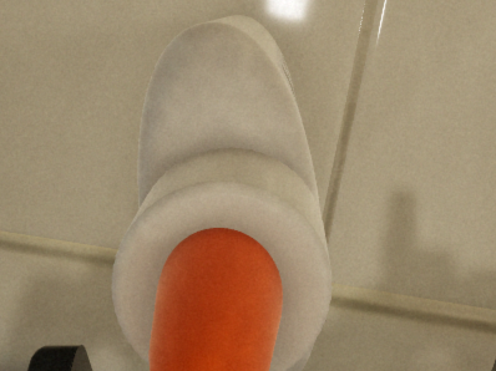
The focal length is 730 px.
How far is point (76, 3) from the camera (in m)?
0.192
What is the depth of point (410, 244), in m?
0.209
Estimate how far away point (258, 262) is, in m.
0.078
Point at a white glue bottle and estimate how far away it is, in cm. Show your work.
Position in the image: (217, 62)
Endpoints: (142, 110), (300, 112)
Apparent size = √((300 - 142)² + (112 - 110)²) = 158 px
Physical size ≈ 2.2 cm
Distance from the camera = focal length · physical size / apparent size = 730 · 2.2 / 158 = 10.2 cm
